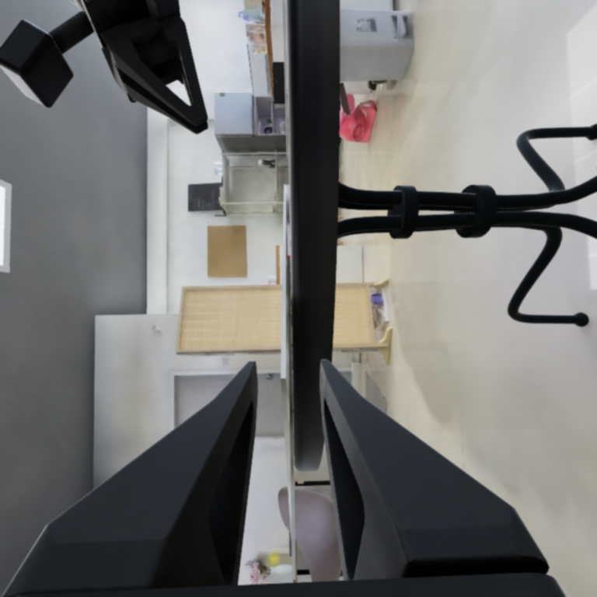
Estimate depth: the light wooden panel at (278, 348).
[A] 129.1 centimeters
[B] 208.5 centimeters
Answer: [B] 208.5 centimeters
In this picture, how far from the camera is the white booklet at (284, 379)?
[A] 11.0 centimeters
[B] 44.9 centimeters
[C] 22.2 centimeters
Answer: [A] 11.0 centimeters
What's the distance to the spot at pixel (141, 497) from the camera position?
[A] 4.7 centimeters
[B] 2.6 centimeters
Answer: [A] 4.7 centimeters
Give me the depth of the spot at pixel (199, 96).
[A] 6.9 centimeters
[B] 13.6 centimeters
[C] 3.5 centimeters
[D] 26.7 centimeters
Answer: [D] 26.7 centimeters
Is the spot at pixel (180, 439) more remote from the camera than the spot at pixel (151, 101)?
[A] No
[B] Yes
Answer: [A] No
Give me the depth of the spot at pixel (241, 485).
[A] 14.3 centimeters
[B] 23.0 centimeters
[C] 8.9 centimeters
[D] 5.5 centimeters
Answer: [C] 8.9 centimeters
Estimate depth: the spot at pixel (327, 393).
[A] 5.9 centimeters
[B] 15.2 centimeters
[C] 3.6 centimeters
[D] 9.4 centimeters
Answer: [D] 9.4 centimeters
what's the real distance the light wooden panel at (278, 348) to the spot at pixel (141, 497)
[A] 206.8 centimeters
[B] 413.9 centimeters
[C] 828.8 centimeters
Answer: [A] 206.8 centimeters
